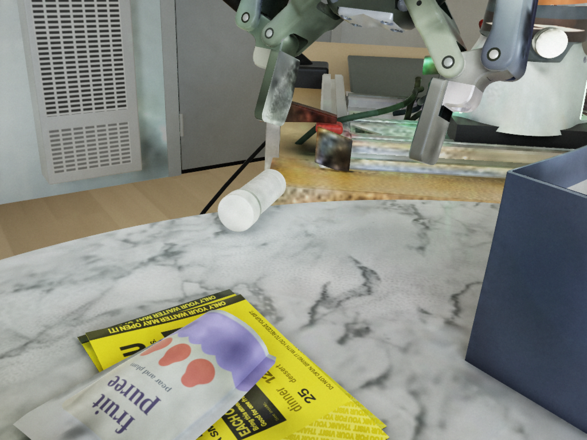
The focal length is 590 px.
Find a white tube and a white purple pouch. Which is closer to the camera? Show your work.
White tube: pixel (270, 178), depth: about 53.0 cm
White purple pouch: pixel (192, 374), depth: about 28.5 cm
Depths: 28.5 < 53.0
Closer to the camera: white purple pouch
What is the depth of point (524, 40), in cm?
25.1
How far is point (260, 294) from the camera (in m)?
0.40
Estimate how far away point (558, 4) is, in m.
0.65
